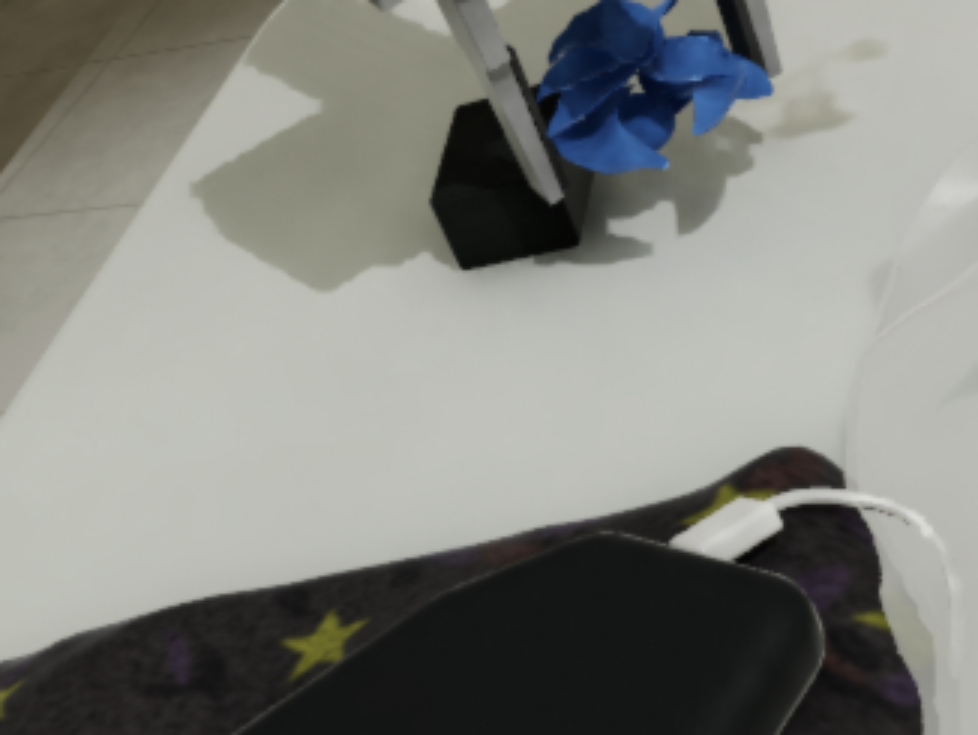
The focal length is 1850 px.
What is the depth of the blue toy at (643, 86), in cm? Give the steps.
Physical size ≈ 4.0 cm
Edge pixels: (589, 9), (674, 130)
Size in the image = √((674 - 589)² + (130 - 9)²) = 148 px
Depth = focal length · physical size / size in the image = 1850 · 4.0 / 148 = 50.0 cm
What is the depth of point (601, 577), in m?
0.361
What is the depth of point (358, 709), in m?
0.360
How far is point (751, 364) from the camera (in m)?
0.460
